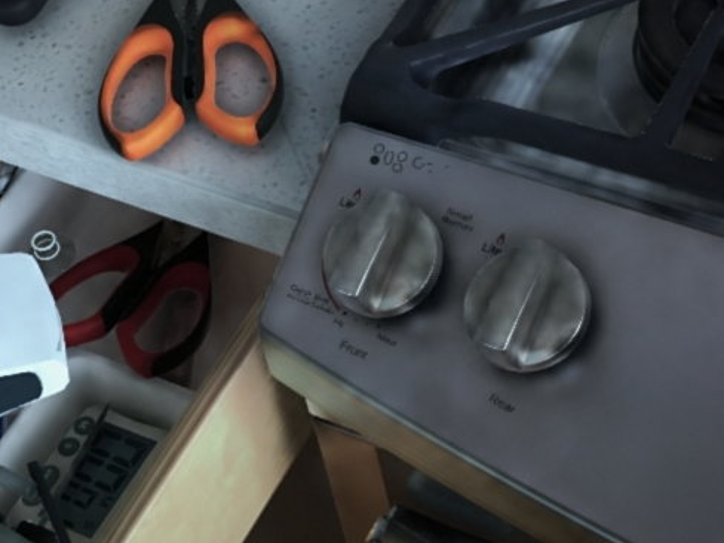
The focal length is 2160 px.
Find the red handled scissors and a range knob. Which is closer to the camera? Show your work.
Red handled scissors: at (181, 270), depth: about 113.6 cm
Range knob: at (515, 309), depth: about 88.0 cm
Comparison: 88.0 < 113.6
Answer: range knob
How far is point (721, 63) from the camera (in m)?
1.008
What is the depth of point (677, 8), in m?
1.037
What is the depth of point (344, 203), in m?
0.967
